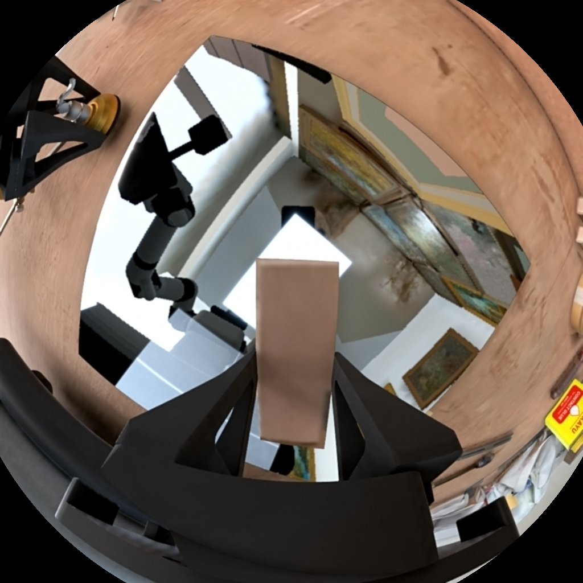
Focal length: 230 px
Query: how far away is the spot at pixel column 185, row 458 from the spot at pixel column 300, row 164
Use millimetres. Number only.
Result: 148
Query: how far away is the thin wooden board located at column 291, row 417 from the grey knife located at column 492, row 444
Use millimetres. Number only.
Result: 362
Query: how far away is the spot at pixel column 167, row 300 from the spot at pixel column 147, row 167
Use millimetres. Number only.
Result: 101
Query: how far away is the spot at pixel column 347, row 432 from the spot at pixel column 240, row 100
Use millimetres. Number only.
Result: 199
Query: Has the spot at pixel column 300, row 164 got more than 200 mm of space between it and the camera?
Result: nope
